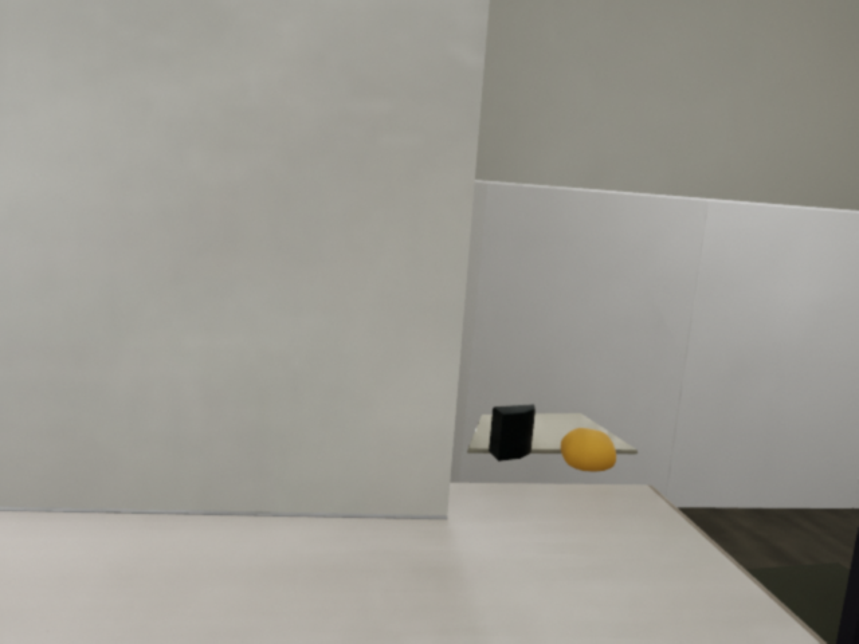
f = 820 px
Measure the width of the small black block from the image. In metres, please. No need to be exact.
Around 0.02m
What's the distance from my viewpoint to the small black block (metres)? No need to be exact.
Around 0.43m
